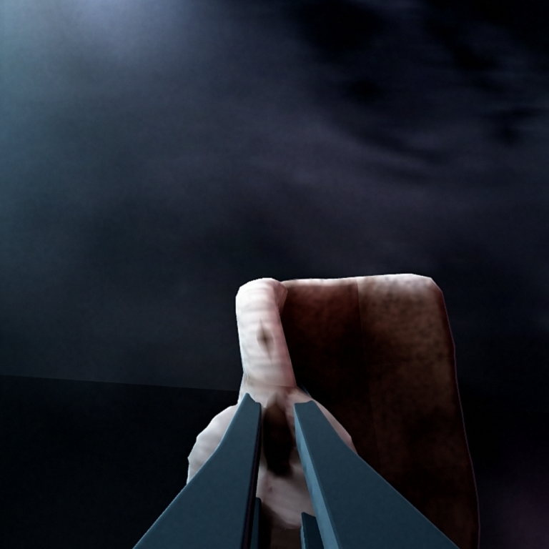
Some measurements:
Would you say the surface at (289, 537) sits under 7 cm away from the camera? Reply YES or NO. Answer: NO
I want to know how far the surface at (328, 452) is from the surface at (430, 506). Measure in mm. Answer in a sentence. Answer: The direct distance between the surface at (328, 452) and the surface at (430, 506) works out to 56 mm.
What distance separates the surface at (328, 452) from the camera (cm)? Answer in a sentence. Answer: Along the camera's viewing axis, the surface at (328, 452) is 6.9 cm out.
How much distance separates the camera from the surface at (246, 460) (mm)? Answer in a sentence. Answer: The surface at (246, 460) is at a depth of 67 mm.
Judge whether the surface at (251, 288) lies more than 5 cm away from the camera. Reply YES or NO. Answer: YES
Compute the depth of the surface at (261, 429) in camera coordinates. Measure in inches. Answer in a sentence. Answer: Measured from the camera, the surface at (261, 429) is 3.5 in away.
